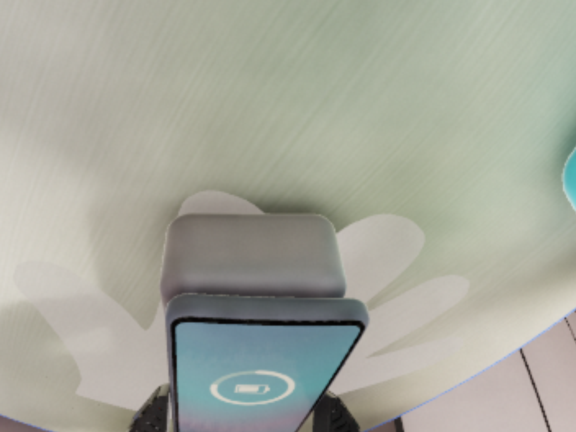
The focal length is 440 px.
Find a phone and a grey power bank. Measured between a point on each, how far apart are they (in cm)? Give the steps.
Phone: at (247, 375), depth ≈ 16.6 cm
Grey power bank: at (254, 251), depth ≈ 15.6 cm
Difference across the image ≈ 5.5 cm
Depth difference = 16.6 - 15.6 = 1.0 cm
Distance = √(difference across the image² + depth difference²) = √(5.5² + 1.0²) = 5.6 cm
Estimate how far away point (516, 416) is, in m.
0.84
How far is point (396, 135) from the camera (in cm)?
15.4
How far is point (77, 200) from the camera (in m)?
0.18
